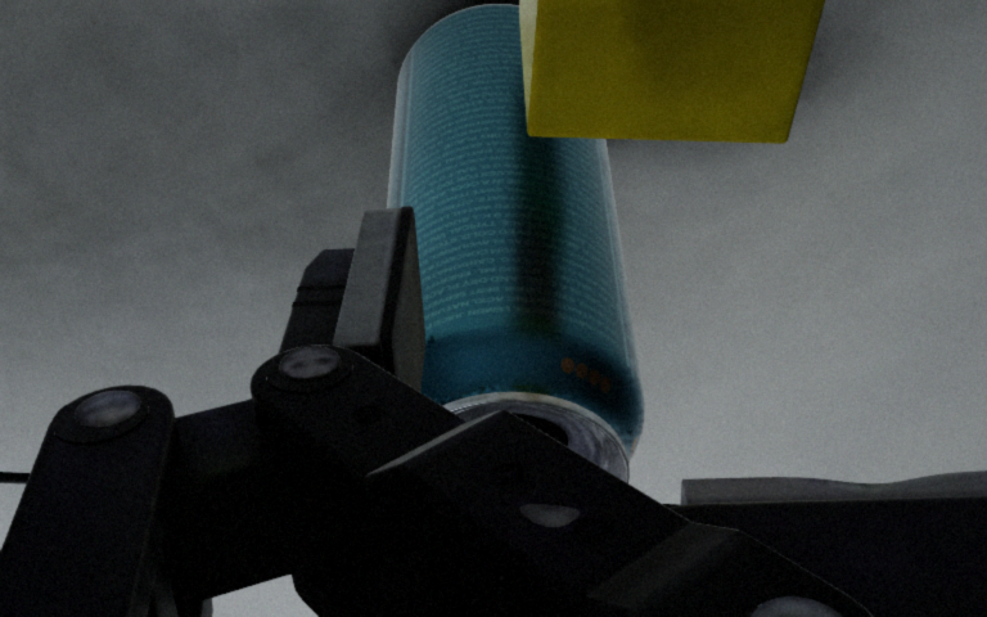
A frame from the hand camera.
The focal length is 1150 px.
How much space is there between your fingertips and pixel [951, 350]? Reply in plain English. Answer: The Euclidean distance from the gripper fingertips to pixel [951, 350] is 341 mm.
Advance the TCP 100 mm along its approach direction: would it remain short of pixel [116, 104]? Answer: Yes
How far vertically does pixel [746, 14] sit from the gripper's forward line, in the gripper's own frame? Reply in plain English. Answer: In the end effector frame, the vertical misalignment between the approach axis and pixel [746, 14] is 17 mm up.
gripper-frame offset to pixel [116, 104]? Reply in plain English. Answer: The fingertips will meet pixel [116, 104] after a gripper-frame move of 161 mm to the left, 59 mm down and 214 mm forward.
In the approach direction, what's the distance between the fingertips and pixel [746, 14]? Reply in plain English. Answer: Counting only the direction the gripper points, pixel [746, 14] is ahead of the jaw tips by 47 mm.
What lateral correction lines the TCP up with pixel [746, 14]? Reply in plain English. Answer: For the fingers to line up with pixel [746, 14], the hand should shift 11 mm to the right.
